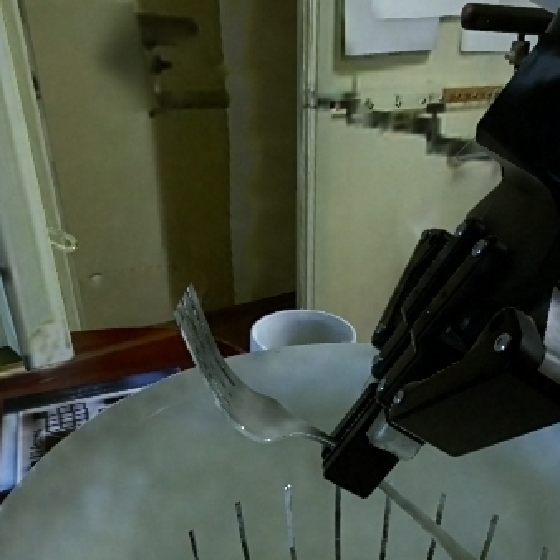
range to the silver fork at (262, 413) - 223 mm.
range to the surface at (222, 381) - 218 mm.
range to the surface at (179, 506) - 270 mm.
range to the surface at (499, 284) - 174 mm.
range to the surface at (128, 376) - 583 mm.
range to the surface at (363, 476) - 215 mm.
